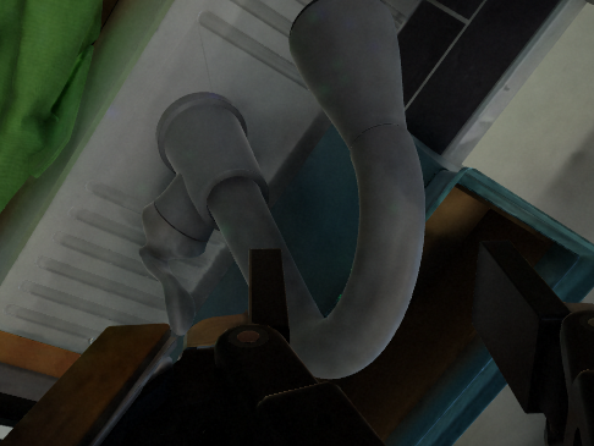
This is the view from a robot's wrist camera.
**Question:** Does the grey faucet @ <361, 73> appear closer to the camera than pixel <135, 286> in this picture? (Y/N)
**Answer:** Y

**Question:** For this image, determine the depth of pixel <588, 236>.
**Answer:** Looks like 143.1 cm.

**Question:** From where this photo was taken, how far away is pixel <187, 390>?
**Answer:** Its depth is about 12.1 cm.

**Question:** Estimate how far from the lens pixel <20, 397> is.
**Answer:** Somewhere near 44.8 cm.

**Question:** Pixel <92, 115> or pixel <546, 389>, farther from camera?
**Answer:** Farther: pixel <92, 115>

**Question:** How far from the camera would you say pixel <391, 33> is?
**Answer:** Approximately 25.4 cm.

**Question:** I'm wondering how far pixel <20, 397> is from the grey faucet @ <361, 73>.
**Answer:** Roughly 31.8 cm.

